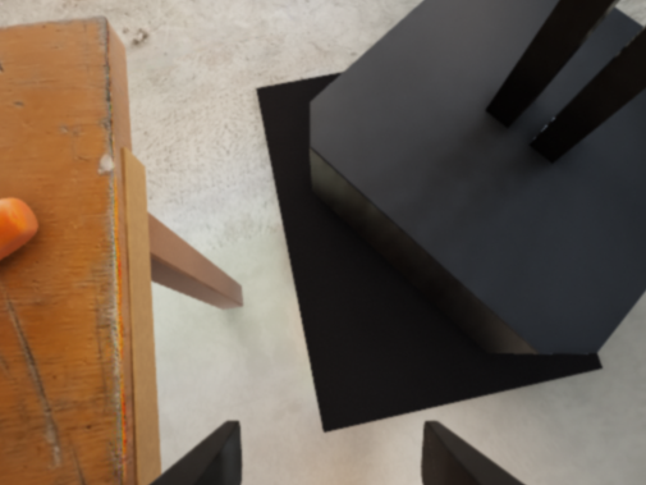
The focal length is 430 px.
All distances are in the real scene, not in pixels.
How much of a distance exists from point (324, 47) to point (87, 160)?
0.98 metres

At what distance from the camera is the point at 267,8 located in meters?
1.11

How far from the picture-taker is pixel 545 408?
0.86 m

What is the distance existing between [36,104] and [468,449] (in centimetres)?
26.3

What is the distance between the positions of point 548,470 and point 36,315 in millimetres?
936

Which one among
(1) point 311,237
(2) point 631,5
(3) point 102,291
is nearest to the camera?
(3) point 102,291

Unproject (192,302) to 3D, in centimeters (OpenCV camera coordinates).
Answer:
(-27.9, 12.8, 91.6)

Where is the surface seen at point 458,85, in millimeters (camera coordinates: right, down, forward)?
(240, -279, 752)

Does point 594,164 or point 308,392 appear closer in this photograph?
point 594,164

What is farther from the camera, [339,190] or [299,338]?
[299,338]

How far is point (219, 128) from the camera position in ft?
3.35

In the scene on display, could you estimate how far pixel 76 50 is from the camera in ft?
0.78

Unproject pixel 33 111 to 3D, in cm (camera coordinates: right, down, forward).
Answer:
(-15.7, -7.1, 22.9)

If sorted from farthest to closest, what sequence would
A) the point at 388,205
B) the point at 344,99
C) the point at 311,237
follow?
the point at 311,237 > the point at 344,99 > the point at 388,205

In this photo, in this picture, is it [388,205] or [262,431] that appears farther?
[262,431]

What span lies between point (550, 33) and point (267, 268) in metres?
0.65

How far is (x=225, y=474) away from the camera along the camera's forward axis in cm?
8.0

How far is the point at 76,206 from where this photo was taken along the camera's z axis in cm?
21.6

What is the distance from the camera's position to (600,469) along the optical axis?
832mm

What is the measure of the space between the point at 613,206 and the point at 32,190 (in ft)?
2.58

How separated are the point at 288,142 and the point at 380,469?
71.5 cm

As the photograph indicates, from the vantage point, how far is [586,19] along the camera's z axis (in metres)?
0.50

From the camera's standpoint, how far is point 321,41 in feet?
3.56
